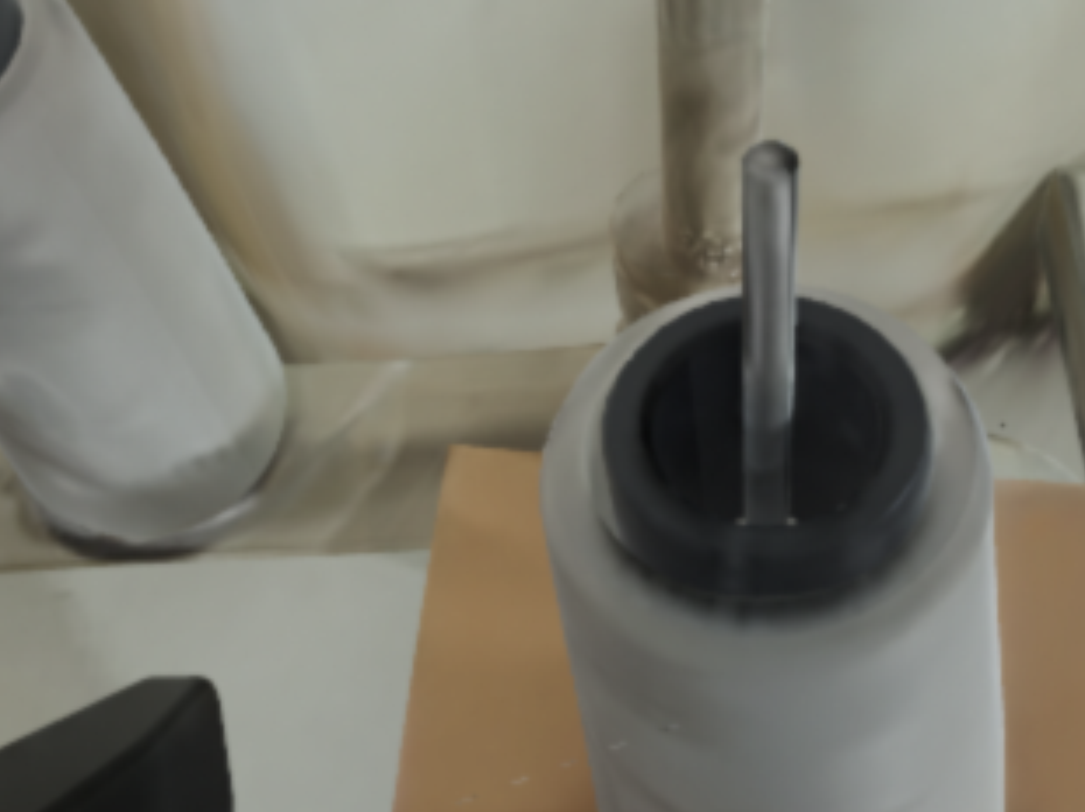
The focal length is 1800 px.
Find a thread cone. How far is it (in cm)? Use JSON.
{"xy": [810, 631], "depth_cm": 15.8}
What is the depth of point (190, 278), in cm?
28.5
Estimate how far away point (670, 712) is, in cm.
17.3
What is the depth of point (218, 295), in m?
0.296
